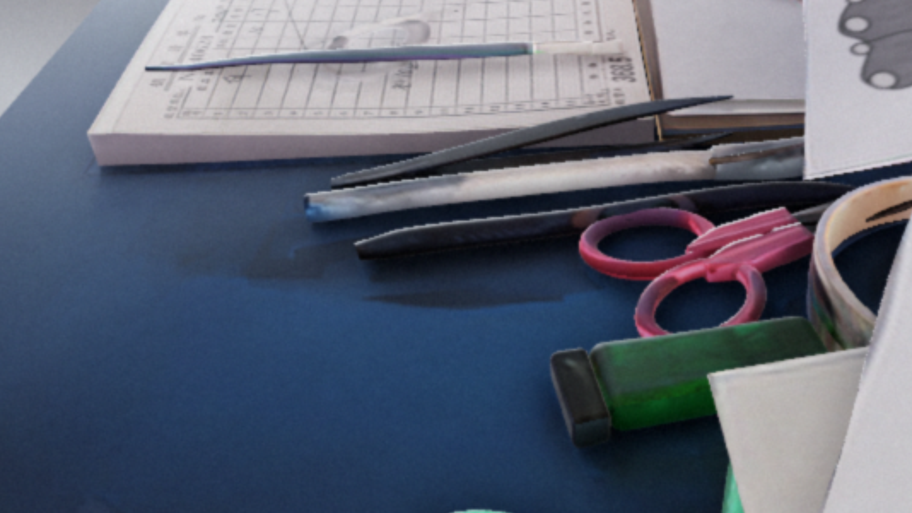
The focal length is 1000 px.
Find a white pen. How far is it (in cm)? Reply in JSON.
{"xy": [390, 197], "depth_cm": 28.2}
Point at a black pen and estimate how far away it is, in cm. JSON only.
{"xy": [707, 199], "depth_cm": 27.1}
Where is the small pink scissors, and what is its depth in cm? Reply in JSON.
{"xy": [726, 241], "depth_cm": 25.7}
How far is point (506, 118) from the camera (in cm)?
30.8
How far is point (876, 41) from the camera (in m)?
0.246
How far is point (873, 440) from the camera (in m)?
0.141
